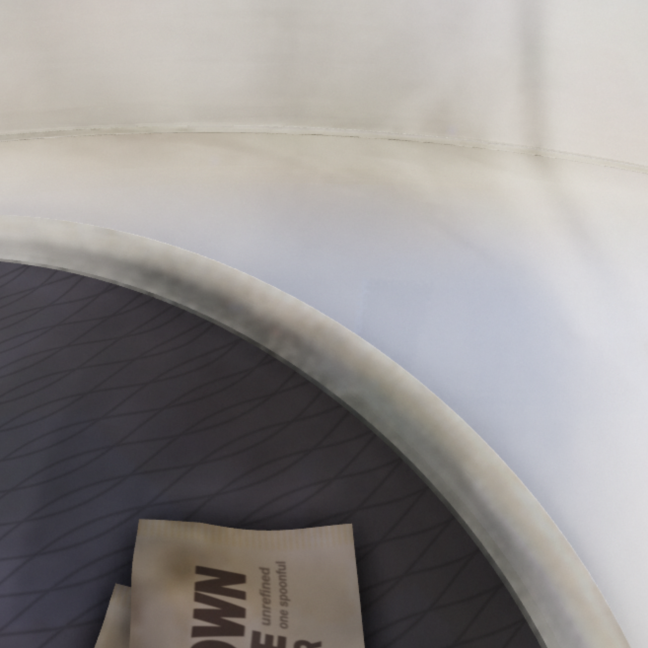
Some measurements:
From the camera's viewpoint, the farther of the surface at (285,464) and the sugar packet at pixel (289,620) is the surface at (285,464).
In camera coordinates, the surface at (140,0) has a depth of twenty-seven centimetres.
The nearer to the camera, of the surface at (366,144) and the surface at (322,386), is the surface at (322,386).
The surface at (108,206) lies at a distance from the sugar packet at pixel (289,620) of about twenty centimetres.
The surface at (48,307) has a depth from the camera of nineteen centimetres.
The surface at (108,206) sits twenty-seven centimetres from the camera.
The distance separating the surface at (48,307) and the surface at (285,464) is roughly nine centimetres.
